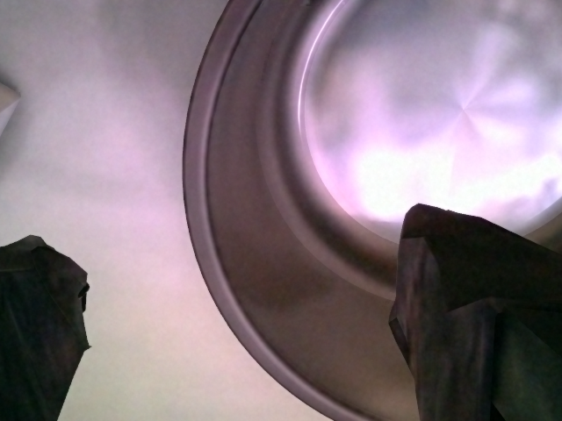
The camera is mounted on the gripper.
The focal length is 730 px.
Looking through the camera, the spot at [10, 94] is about 0.17 metres away.
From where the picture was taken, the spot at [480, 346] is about 0.06 metres away.
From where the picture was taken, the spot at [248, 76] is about 0.15 metres away.
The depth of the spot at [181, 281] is 0.20 metres.
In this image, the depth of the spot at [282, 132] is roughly 0.18 metres.
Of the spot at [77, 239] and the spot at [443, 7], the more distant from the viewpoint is the spot at [77, 239].
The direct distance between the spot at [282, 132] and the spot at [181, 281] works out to 0.05 metres.
